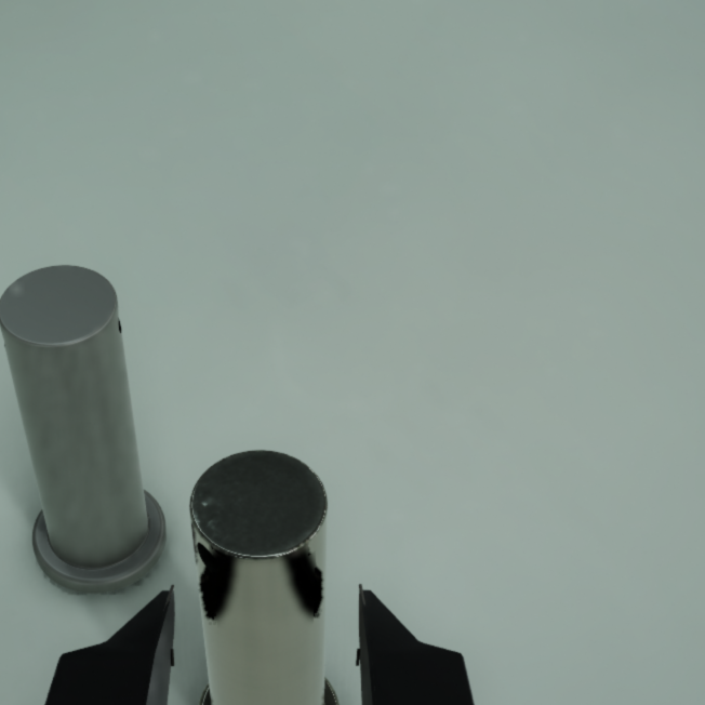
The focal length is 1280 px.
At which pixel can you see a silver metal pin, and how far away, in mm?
[263, 539], 176 mm

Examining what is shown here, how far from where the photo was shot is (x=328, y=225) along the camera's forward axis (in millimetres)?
325

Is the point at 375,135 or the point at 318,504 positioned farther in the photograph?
the point at 375,135

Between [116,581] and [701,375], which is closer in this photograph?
[116,581]

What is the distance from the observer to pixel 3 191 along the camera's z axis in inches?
13.05

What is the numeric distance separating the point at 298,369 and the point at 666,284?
0.305 ft

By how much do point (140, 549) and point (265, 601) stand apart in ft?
0.237

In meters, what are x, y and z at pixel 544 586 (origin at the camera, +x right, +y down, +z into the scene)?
(0.037, 0.045, 0.250)

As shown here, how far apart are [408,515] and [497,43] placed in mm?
181

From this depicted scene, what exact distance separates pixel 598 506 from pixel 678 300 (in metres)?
0.068

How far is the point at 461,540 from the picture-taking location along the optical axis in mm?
257

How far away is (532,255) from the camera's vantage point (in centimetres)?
31.9

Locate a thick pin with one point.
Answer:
[71,341]

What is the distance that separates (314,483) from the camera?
183 millimetres

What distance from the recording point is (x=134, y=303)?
30.3 centimetres

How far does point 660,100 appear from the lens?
368 mm

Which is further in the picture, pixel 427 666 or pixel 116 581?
pixel 116 581

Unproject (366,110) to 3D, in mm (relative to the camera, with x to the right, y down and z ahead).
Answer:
(4, -68, 361)

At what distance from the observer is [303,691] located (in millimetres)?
203
